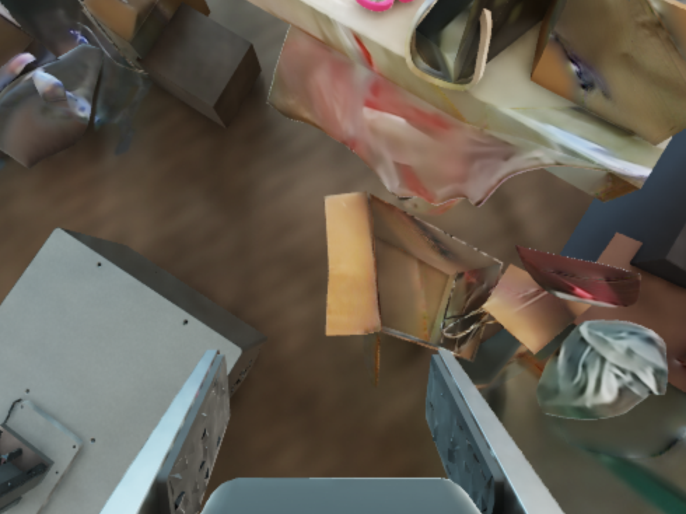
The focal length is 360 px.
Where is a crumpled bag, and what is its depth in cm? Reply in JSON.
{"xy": [625, 363], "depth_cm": 60.8}
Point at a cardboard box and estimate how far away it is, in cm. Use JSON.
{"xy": [616, 48], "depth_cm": 33.5}
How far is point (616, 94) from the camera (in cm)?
37.2
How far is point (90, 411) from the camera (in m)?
0.78
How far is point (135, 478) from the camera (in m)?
0.07
